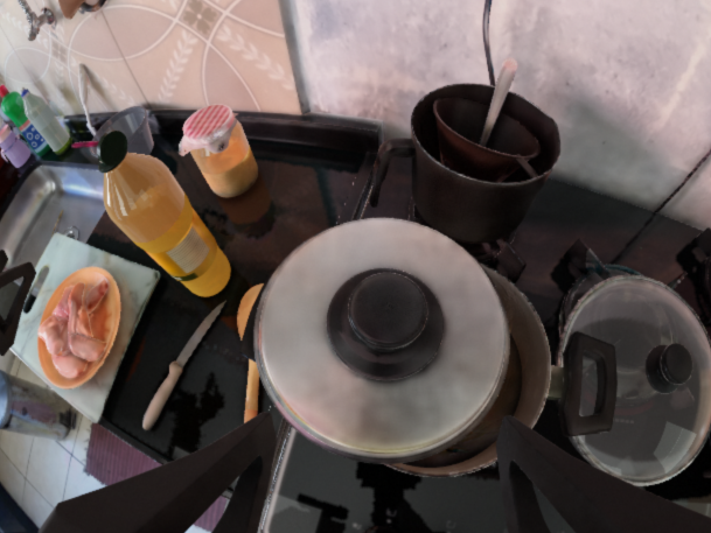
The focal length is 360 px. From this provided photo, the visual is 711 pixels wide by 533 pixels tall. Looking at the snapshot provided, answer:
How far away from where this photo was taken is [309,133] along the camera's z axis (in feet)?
1.847

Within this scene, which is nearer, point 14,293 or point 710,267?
point 710,267

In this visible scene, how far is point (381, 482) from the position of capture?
0.326m

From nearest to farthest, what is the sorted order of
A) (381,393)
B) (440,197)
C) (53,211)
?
(381,393) → (440,197) → (53,211)

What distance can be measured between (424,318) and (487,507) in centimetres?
26.7

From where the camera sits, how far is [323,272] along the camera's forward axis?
0.772 feet

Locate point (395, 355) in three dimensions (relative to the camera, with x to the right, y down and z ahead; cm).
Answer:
(2.2, 5.1, 20.2)

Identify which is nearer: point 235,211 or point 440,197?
point 440,197

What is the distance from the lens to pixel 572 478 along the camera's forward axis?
5.6 centimetres

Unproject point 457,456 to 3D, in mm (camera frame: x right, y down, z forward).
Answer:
(78, 150, 249)

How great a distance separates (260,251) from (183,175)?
248 mm

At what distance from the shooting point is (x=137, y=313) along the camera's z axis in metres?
0.454

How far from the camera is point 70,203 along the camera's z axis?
0.781 metres

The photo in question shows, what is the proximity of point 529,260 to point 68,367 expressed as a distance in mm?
663

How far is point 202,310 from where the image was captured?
1.521ft

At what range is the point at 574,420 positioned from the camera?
0.670 feet

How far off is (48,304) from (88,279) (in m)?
0.097
